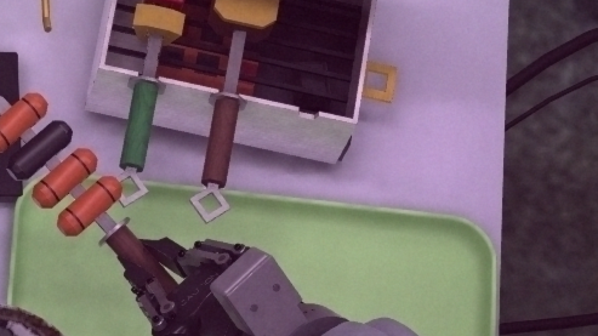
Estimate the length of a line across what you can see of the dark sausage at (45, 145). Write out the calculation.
Physical size ~ 5.5 cm
Edge pixels: (11, 175), (69, 125)
Size in pixels = sqrt((69 - 11)**2 + (175 - 125)**2) = 77 px
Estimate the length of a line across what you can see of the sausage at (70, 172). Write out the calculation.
Physical size ~ 5.5 cm
Edge pixels: (35, 203), (93, 153)
Size in pixels = sqrt((93 - 35)**2 + (203 - 153)**2) = 77 px
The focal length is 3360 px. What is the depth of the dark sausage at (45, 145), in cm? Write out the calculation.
Depth = focal length * physical size / size in pixels = 3360 * 5.5 / 77 = 240.0 cm
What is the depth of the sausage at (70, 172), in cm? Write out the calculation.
Depth = focal length * physical size / size in pixels = 3360 * 5.5 / 77 = 240.0 cm
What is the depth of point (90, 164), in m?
2.412
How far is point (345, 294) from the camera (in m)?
2.573
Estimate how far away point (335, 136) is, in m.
2.560
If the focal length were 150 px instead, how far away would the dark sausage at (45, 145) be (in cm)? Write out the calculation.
Depth = focal length * physical size / size in pixels = 150 * 5.5 / 77 = 10.7 cm
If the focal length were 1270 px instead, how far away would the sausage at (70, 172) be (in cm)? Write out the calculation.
Depth = focal length * physical size / size in pixels = 1270 * 5.5 / 77 = 90.7 cm
